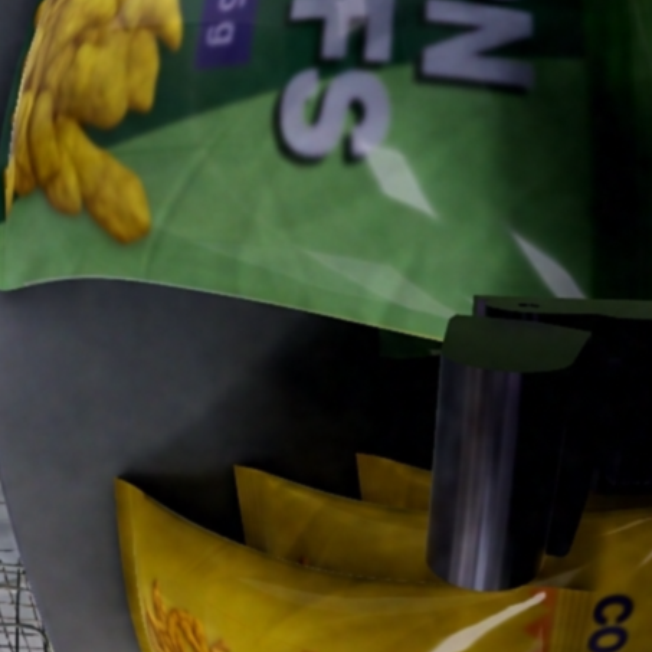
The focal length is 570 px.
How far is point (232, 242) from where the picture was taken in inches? Approx. 5 inches
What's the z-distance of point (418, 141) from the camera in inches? Approx. 4 inches
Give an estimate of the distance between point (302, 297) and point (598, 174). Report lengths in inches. Approx. 3 inches
